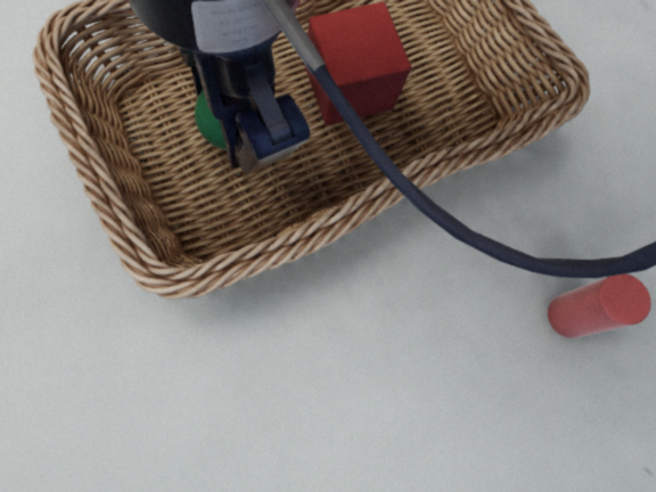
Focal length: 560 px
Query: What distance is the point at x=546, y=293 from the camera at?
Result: About 37.4 cm
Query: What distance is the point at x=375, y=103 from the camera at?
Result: About 36.1 cm
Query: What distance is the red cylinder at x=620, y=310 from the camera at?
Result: About 31.1 cm
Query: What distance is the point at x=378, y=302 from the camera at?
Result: About 36.0 cm
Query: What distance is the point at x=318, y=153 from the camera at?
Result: About 36.7 cm
